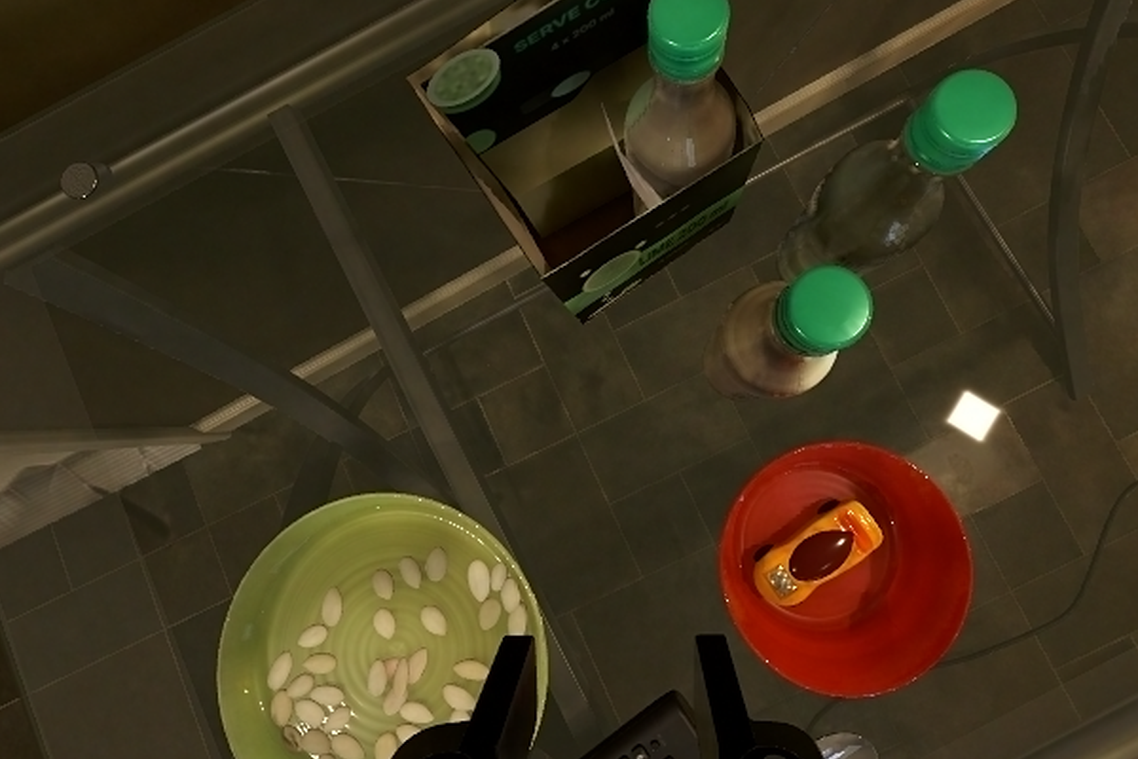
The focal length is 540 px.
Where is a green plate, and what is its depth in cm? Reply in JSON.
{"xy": [401, 522], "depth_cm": 31.7}
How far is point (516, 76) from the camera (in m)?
0.19
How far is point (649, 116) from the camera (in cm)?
21.2
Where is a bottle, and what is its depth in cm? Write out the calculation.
Location: (738, 344)
Endpoints: (730, 305), (793, 396)
Apparent size = √((793 − 730)² + (396 − 305)²) = 111 px
Actual size ≈ 4.4 cm
Depth = focal length × actual size / apparent size = 540 × 4.4 / 111 = 21.4 cm
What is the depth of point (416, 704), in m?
0.30
